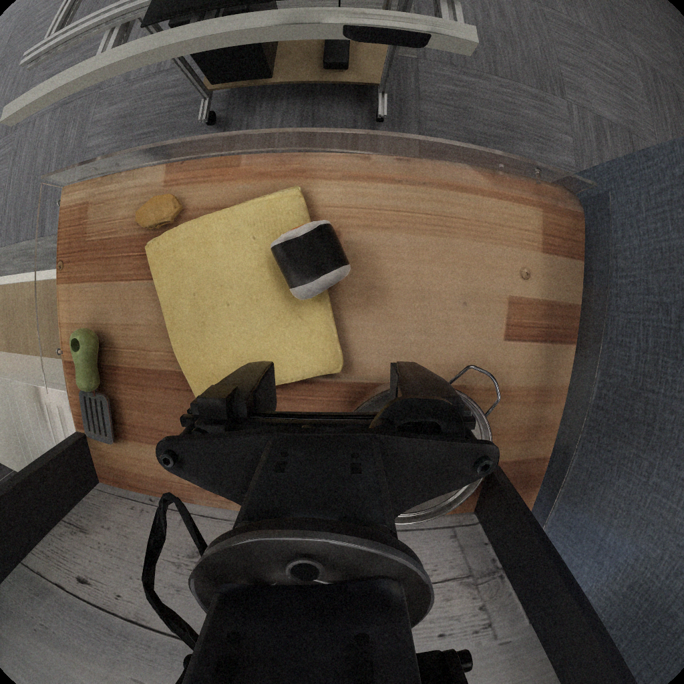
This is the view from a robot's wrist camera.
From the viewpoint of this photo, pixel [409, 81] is 0.666m away.
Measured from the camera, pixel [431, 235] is 0.182m away.
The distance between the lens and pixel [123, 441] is 0.209m.
